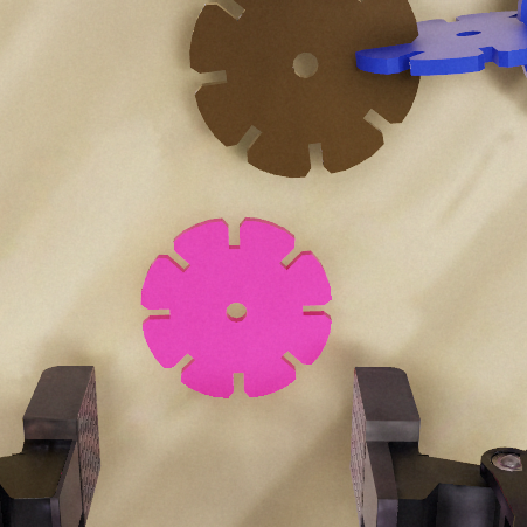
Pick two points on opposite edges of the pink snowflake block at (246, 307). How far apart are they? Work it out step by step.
Real size ≈ 2.6 cm
Edges: (146, 307), (302, 307)
Size in the image = 302 - 146 = 156 px
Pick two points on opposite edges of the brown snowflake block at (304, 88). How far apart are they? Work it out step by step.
Real size ≈ 3.1 cm
Edges: (197, 88), (416, 88)
Size in the image = 416 - 197 = 219 px
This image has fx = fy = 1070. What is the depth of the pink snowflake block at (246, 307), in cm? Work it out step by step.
Distance from the camera = focal length · real size / size in the image = 1070 · 2.6 / 156 = 17.8 cm
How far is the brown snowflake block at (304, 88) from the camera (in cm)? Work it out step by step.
Distance from the camera = focal length · real size / size in the image = 1070 · 3.1 / 219 = 15.1 cm
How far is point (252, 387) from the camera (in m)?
0.186
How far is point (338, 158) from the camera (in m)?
0.156
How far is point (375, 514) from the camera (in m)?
0.138
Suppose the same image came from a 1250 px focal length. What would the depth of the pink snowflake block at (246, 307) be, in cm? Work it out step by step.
Distance from the camera = focal length · real size / size in the image = 1250 · 2.6 / 156 = 20.8 cm
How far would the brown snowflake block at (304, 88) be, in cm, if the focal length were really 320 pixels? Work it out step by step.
Distance from the camera = focal length · real size / size in the image = 320 · 3.1 / 219 = 4.5 cm
